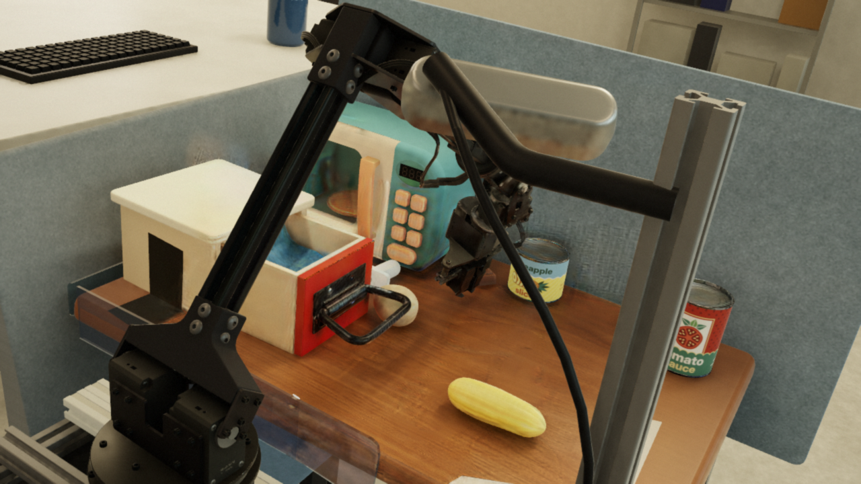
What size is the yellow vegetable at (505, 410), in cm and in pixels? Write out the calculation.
True size ≈ 9.1 cm
Edge pixels: (448, 387), (546, 426)
Size in pixels = √((546 − 448)² + (426 − 387)²) = 105 px
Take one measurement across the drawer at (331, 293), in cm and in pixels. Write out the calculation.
True size ≈ 13.5 cm
Edge pixels: (303, 355), (358, 235)
Size in pixels = √((358 − 303)² + (355 − 235)²) = 132 px
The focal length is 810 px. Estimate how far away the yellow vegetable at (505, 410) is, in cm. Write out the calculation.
Distance from the camera = focal length × true size ÷ size in pixels = 810 × 9.1 ÷ 105 = 70.2 cm
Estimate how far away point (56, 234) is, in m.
0.808
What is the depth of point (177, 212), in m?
0.777
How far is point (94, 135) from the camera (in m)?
0.841
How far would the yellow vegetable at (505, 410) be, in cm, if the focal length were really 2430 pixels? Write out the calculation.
Distance from the camera = focal length × true size ÷ size in pixels = 2430 × 9.1 ÷ 105 = 210.6 cm
